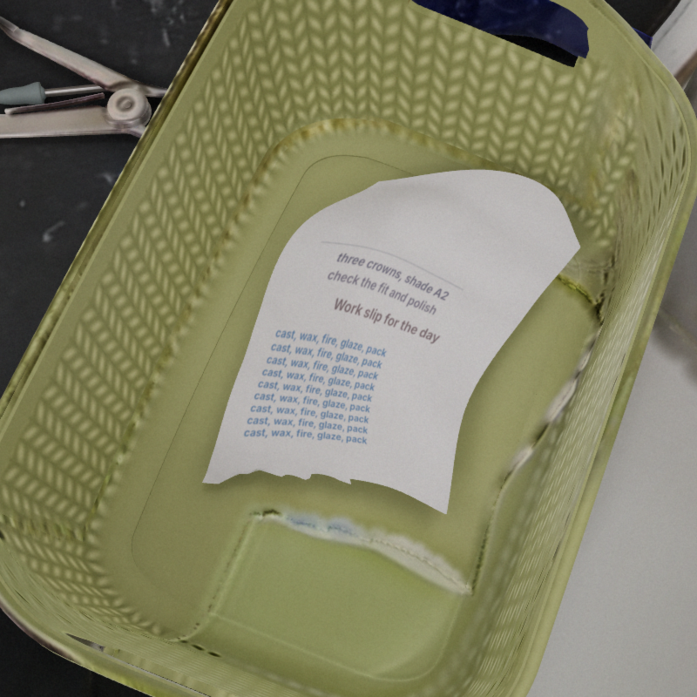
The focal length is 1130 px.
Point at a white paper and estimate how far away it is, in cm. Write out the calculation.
Pixel: (442, 295)
Edge pixels: (318, 473), (470, 170)
Size in the image = √((470 − 318)² + (473 − 170)²) = 339 px
Real size ≈ 9.1 cm
Distance from the camera = focal length × real size / size in the image = 1130 × 9.1 / 339 = 30.3 cm
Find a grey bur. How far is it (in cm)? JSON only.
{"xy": [30, 91], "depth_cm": 33.0}
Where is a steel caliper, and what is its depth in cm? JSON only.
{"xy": [129, 93], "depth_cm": 33.2}
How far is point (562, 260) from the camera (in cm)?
30.1
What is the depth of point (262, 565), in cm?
30.0
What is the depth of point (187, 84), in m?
0.254
